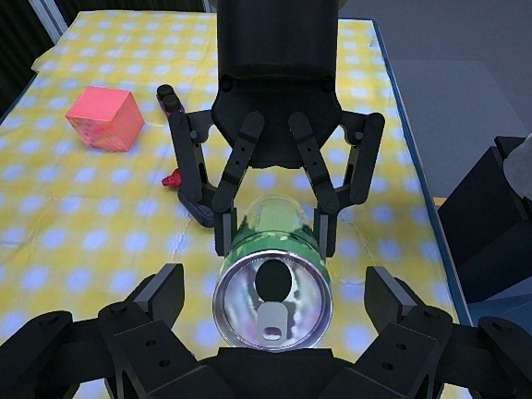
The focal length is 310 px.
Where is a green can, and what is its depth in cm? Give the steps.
Position in the image: (287, 274)
Opposite edges: (221, 265), (330, 280)
Size in pixels = √((330 − 221)² + (280 − 265)²) = 110 px
Real size ≈ 5.1 cm
Depth = focal length × real size ÷ size in pixels = 310 × 5.1 ÷ 110 = 14.4 cm
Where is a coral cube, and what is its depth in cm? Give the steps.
Position in the image: (112, 110)
Opposite edges: (101, 148), (108, 87)
Size in pixels = √((108 − 101)² + (148 − 87)²) = 61 px
Real size ≈ 9.5 cm
Depth = focal length × real size ÷ size in pixels = 310 × 9.5 ÷ 61 = 48.3 cm
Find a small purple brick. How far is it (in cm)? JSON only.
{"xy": [170, 101], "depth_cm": 50.8}
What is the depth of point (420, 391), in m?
0.080
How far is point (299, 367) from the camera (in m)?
0.077
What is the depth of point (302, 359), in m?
0.080
